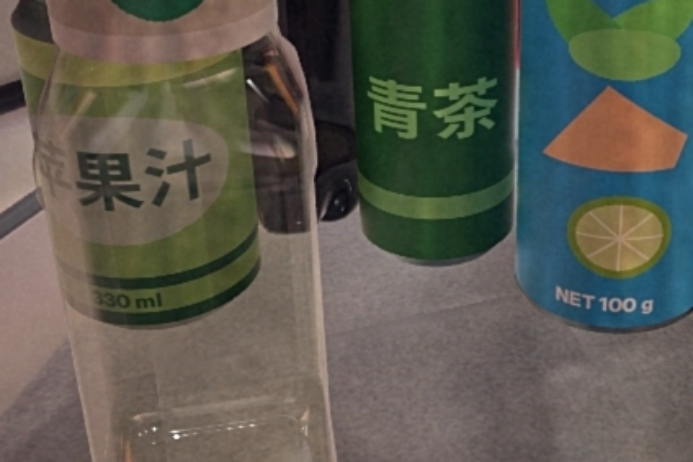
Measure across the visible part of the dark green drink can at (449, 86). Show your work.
Actual size ≈ 5.6 cm
Endpoints: (353, 86), (516, 86)
Size in the image = 516 - 353 = 163 px
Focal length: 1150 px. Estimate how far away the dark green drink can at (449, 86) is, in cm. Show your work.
Depth = focal length · actual size / size in the image = 1150 · 5.6 / 163 = 39.5 cm
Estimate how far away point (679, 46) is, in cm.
33.6
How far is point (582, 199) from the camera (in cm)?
35.9
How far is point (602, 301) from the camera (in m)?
0.372
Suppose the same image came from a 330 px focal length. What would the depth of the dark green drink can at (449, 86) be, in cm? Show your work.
Depth = focal length · actual size / size in the image = 330 · 5.6 / 163 = 11.3 cm
